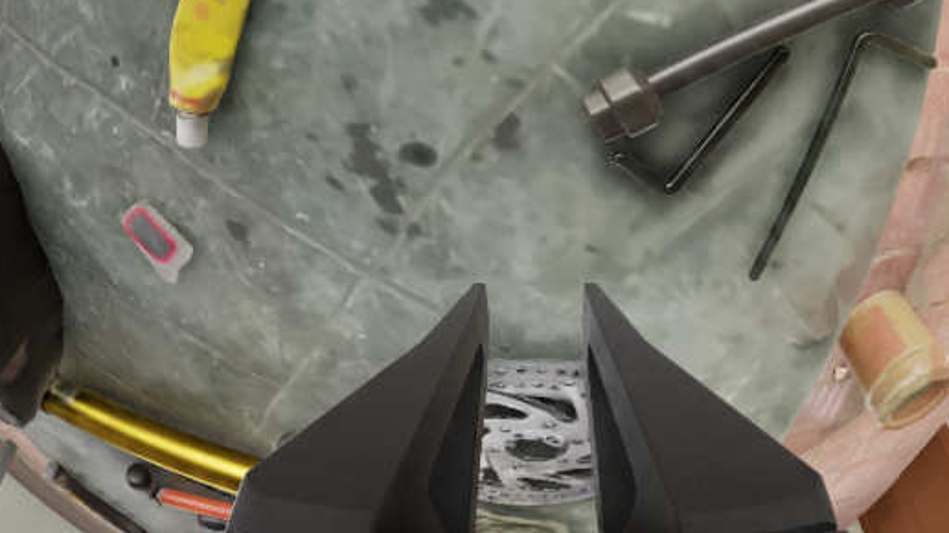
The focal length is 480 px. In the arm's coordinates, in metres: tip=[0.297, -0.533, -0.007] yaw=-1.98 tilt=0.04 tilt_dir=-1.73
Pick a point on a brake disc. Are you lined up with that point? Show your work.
Brake disc: at (512, 377)
Where the gripper would land: (529, 186)
Offset right in the image ≈ -0.011 m
Offset up in the image ≈ -0.098 m
Image right, in the arm's axes = (cos(yaw), sin(yaw)) = (cos(-1.98), sin(-1.98)) = (-0.398, -0.917)
Image up, in the arm's axes = (-sin(yaw), cos(yaw)) = (0.917, -0.398)
Move = offset right × image right + offset up × image up = -0.011 × (-0.398, -0.917) + (-0.098) × (0.917, -0.398) = (-0.085, 0.049) m
Goal = tip + move = (0.297, -0.533) + (-0.085, 0.049) = (0.212, -0.484) m
Length of the move = √((-0.085)² + 0.049²) = 0.098 m
Lined up (within 0.02 m)? 0.098 ≥ 0.02, so no
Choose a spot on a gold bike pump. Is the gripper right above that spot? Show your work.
Gold bike pump: at (127, 432)
Where the gripper would land: (529, 186)
Offset right in the image ≈ -0.299 m
Offset up in the image ≈ -0.163 m
Image right, in the arm's axes = (cos(yaw), sin(yaw)) = (cos(-1.98), sin(-1.98)) = (-0.398, -0.917)
Image up, in the arm's axes = (-sin(yaw), cos(yaw)) = (0.917, -0.398)
Move = offset right × image right + offset up × image up = -0.299 × (-0.398, -0.917) + (-0.163) × (0.917, -0.398) = (-0.030, 0.339) m
Goal = tip + move = (0.297, -0.533) + (-0.030, 0.339) = (0.267, -0.194) m
Length of the move = √((-0.030)² + 0.339²) = 0.340 m
Lined up (within 0.02 m)? 0.340 ≥ 0.02, so no
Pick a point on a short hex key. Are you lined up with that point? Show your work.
Short hex key: at (732, 109)
Where the gripper would land: (529, 186)
Offset right in the image ≈ 0.065 m
Offset up in the image ≈ 0.033 m
Image right, in the arm's axes = (cos(yaw), sin(yaw)) = (cos(-1.98), sin(-1.98)) = (-0.398, -0.917)
Image up, in the arm's axes = (-sin(yaw), cos(yaw)) = (0.917, -0.398)
Move = offset right × image right + offset up × image up = 0.065 × (-0.398, -0.917) + 0.033 × (0.917, -0.398) = (0.004, -0.073) m
Goal = tip + move = (0.297, -0.533) + (0.004, -0.073) = (0.301, -0.606) m
Length of the move = √(0.004² + (-0.073)²) = 0.073 m
Lined up (within 0.02 m)? 0.073 ≥ 0.02, so no
